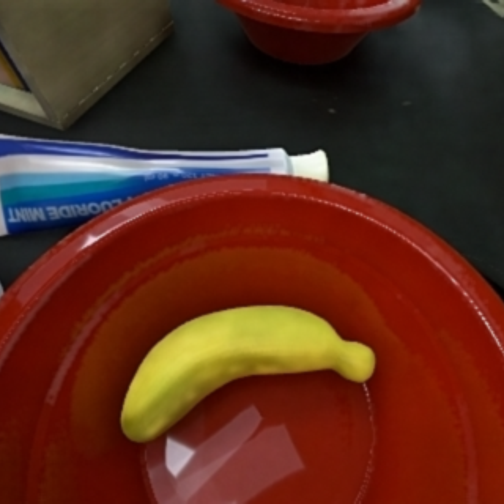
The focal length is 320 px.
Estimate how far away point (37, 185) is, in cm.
15.1
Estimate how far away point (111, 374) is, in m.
0.119
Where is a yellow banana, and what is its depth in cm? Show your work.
Location: (260, 352)
Opposite edges: (127, 391), (336, 333)
Size in the image = sqrt((336 - 127)**2 + (391 - 333)**2) = 217 px
Real size ~ 7.9 cm
Distance from the camera = focal length * real size / size in the image = 320 * 7.9 / 217 = 11.6 cm
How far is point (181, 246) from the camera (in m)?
0.129
